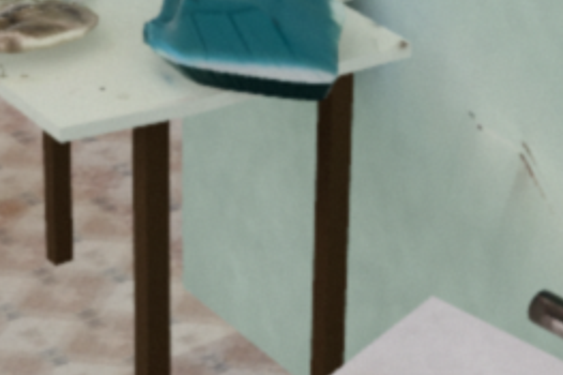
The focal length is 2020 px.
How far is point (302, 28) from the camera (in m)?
2.604
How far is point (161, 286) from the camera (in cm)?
268.8
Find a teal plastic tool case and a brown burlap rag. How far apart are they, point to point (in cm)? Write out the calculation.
Teal plastic tool case: at (279, 33), depth ~ 256.0 cm
Brown burlap rag: at (3, 33), depth ~ 258.1 cm
Gap in the image plane ~ 35.6 cm
Depth gap = 258.1 - 256.0 = 2.1 cm
Total distance = sqrt(gap in the image plane**2 + depth gap**2) = sqrt(35.6**2 + 2.1**2) = 35.7 cm
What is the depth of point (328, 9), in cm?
269.6
